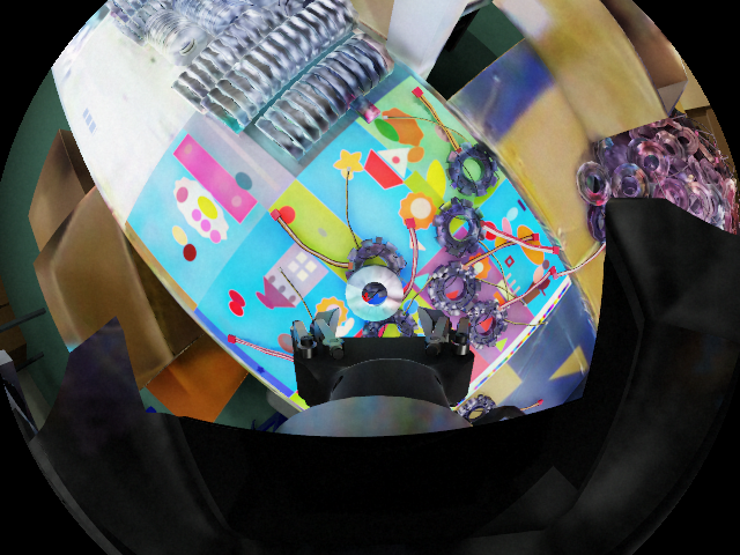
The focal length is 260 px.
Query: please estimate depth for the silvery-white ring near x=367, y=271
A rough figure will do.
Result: ~26 cm.
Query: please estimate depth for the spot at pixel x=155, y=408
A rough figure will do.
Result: ~108 cm.
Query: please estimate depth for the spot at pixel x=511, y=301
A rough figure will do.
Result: ~29 cm.
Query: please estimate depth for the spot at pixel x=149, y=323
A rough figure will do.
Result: ~41 cm.
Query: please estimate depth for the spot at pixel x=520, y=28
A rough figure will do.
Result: ~20 cm.
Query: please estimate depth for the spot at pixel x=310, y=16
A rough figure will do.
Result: ~17 cm.
